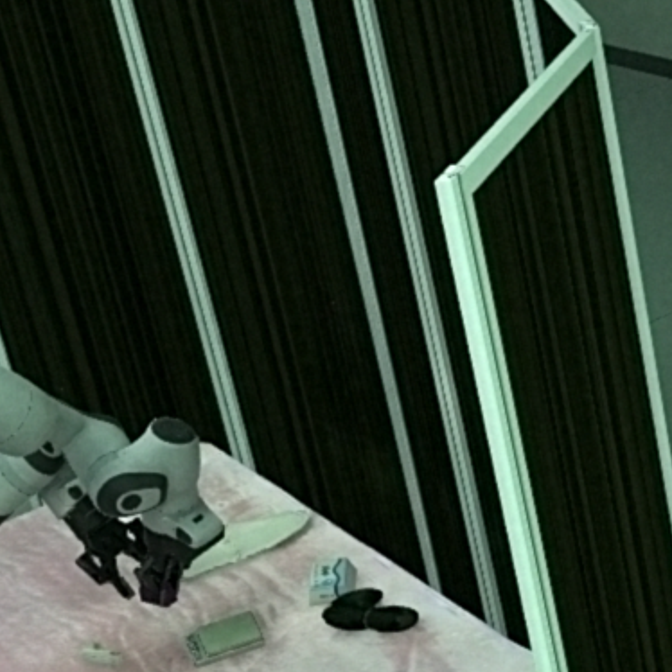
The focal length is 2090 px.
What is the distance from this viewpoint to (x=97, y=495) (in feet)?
10.350

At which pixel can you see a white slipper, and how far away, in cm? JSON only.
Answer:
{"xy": [286, 525], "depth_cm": 370.8}

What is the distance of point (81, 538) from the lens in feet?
11.147

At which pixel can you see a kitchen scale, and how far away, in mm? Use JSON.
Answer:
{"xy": [209, 635], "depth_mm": 3396}

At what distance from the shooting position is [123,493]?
314.6 centimetres

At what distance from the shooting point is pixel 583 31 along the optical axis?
251.6cm

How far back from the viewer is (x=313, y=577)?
136.74 inches

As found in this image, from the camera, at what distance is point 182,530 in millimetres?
3231

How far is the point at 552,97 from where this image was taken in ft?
7.774
